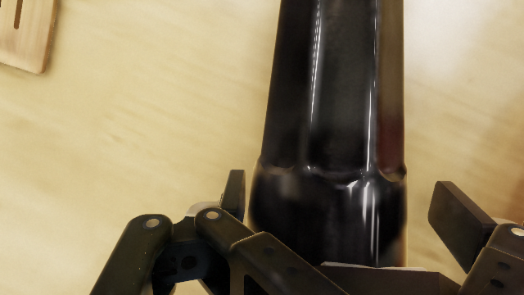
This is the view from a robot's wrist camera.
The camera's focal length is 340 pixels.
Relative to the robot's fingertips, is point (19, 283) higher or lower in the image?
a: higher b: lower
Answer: b
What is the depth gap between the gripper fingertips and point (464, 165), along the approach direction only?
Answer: 2.4 cm.
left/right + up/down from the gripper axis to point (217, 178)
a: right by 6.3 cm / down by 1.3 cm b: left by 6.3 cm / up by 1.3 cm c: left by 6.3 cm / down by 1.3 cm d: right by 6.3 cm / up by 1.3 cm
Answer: c
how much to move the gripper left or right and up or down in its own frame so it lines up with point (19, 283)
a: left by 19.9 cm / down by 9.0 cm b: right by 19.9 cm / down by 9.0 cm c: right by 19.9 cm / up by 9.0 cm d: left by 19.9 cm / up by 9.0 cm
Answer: a
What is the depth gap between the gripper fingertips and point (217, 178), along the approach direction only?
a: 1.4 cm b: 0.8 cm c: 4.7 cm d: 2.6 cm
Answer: d
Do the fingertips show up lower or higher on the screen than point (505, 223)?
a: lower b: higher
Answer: b
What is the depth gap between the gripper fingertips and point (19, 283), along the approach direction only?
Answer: 1.7 cm.
